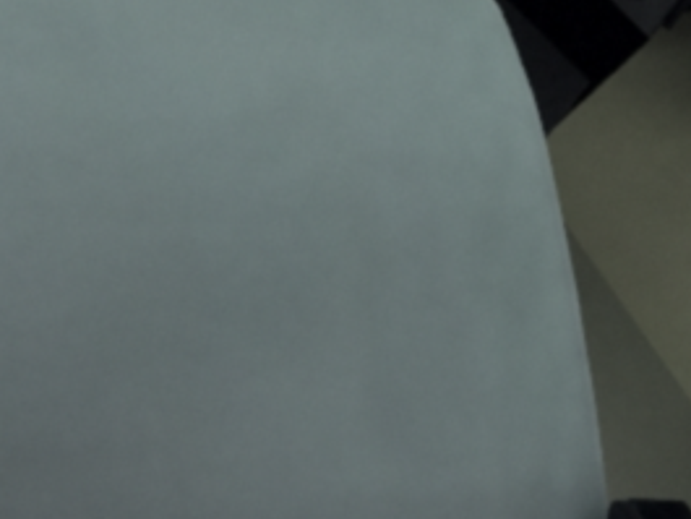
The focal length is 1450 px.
measured depth of the spot at pixel 293,76 (cm): 16.4
measured depth of the spot at pixel 661,436 (cm): 184.6
measured depth of the spot at pixel 189,1 (cm): 16.9
measured depth of the spot at pixel 363,348 (cm): 14.7
measured depth of the spot at pixel 110,157 (cm): 15.7
measured depth of the spot at pixel 509,366 (cm): 14.8
distance between the spot at pixel 293,76 and the spot at pixel 661,436 (cm): 174.6
